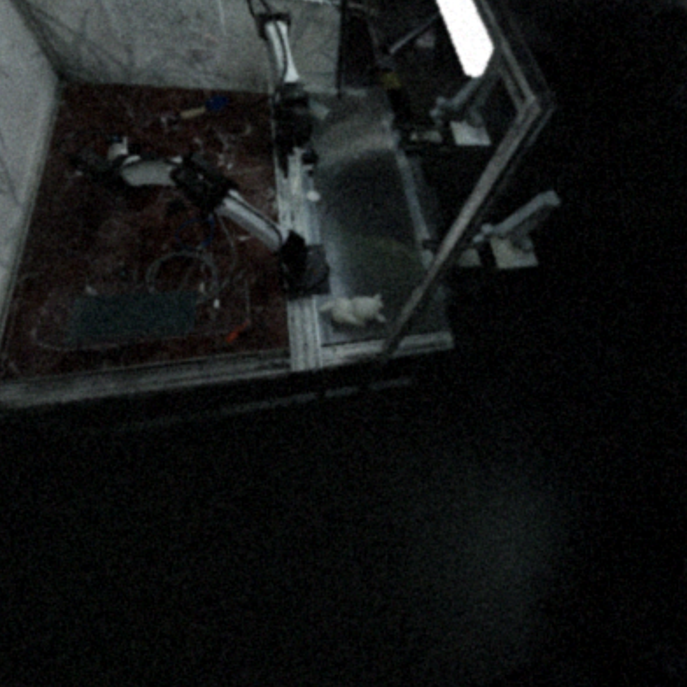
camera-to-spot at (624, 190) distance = 1.54m
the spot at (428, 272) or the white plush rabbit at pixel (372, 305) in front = the spot at (428, 272)
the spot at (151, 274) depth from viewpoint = 1.24m
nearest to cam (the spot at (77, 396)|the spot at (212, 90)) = the spot at (77, 396)
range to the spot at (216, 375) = 1.22m
